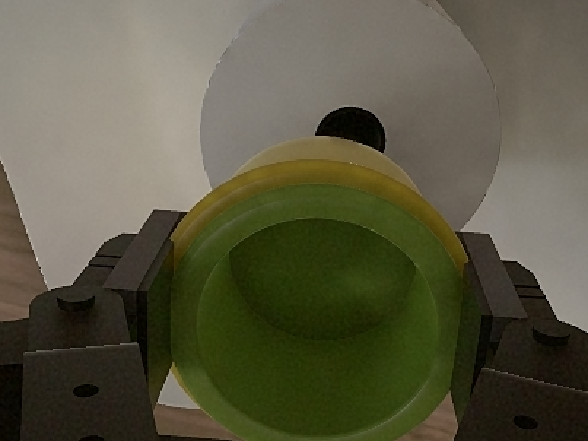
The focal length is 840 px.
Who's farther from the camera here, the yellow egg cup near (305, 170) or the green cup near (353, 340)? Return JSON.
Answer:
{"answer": "green cup"}
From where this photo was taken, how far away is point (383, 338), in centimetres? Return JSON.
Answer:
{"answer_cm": 16.8}
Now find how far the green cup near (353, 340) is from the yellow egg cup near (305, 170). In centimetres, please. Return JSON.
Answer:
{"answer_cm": 5.4}
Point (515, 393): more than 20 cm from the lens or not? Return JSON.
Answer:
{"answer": false}
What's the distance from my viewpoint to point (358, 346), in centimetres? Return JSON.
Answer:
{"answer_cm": 17.1}
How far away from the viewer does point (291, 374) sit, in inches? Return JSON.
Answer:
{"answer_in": 6.4}
